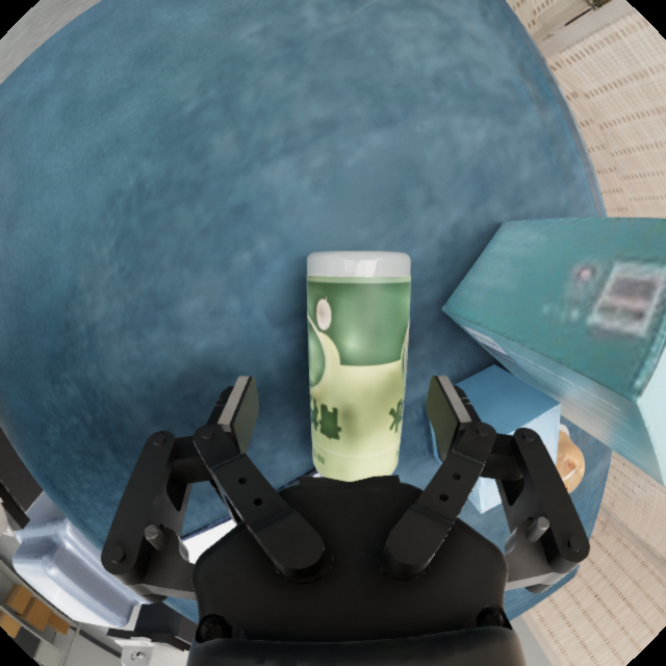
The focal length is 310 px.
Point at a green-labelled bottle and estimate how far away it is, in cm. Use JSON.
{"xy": [373, 293], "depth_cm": 14.9}
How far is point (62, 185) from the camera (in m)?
0.16
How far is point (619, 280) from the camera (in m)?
0.09
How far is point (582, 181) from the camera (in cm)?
21.2
